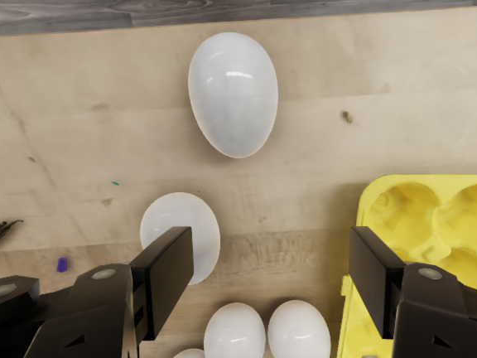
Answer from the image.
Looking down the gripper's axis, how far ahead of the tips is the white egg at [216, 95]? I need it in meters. That'd be 0.012 meters.
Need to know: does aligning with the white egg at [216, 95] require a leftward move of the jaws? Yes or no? Yes.
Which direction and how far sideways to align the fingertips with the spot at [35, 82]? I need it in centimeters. 13.9 centimeters left, approximately.
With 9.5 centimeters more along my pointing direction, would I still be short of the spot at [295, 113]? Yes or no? No.
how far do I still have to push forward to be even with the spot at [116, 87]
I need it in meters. Something like 0.054 meters.
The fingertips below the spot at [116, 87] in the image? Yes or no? Yes.
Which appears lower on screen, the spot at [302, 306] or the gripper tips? In the picture, the spot at [302, 306] appears lower than the gripper tips.
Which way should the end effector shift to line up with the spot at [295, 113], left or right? Going by the photo, right.
